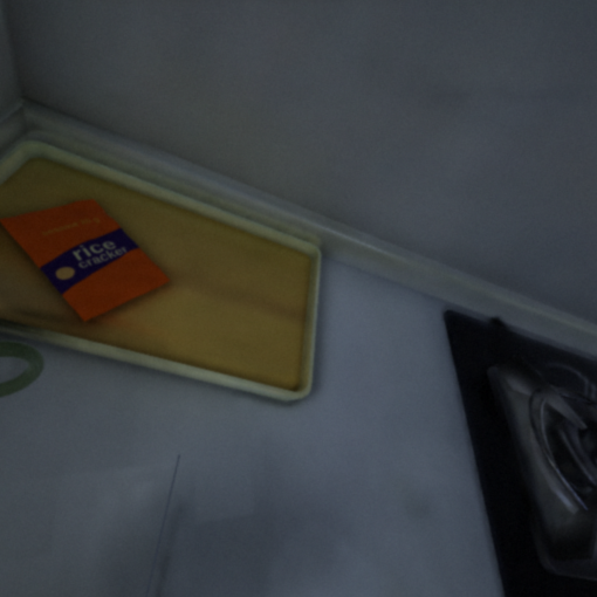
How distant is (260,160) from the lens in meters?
0.419

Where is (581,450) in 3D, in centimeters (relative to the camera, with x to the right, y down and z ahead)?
(32.3, 17.3, 40.9)

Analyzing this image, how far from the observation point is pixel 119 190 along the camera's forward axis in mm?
404

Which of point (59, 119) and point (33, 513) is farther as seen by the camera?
point (59, 119)

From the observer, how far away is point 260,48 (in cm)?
33.2

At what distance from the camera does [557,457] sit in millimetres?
418

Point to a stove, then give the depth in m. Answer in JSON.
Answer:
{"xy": [516, 371], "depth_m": 0.452}

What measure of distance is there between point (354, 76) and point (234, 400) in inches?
12.88

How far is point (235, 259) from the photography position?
41.2 centimetres

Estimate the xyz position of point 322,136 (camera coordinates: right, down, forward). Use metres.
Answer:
(0.026, -0.178, 0.391)

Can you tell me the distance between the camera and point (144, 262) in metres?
0.350

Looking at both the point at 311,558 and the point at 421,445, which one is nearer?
the point at 311,558

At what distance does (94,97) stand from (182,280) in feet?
0.711

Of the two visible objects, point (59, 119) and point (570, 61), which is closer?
point (570, 61)

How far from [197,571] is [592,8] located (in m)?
0.529

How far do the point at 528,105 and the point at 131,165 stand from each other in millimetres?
425

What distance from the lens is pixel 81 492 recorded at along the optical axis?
0.815 ft

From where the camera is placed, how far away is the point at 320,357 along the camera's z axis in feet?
1.287

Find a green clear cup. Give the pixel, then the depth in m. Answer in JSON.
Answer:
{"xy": [27, 351], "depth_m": 0.217}

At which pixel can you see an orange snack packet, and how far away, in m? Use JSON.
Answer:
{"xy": [94, 268], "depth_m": 0.323}
